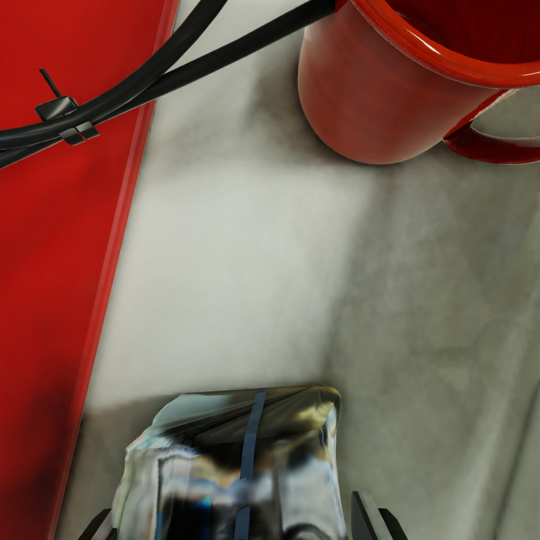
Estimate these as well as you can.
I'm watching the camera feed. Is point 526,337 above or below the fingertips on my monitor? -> above
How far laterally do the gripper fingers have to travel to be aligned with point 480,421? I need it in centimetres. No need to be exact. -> 12 centimetres to the right
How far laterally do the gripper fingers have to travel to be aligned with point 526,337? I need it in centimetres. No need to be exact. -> 14 centimetres to the right
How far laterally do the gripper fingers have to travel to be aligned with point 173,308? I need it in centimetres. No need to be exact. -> 4 centimetres to the left
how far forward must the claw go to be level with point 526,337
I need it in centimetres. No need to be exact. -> 2 centimetres
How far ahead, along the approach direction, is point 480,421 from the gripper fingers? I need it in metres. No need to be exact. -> 0.02 metres
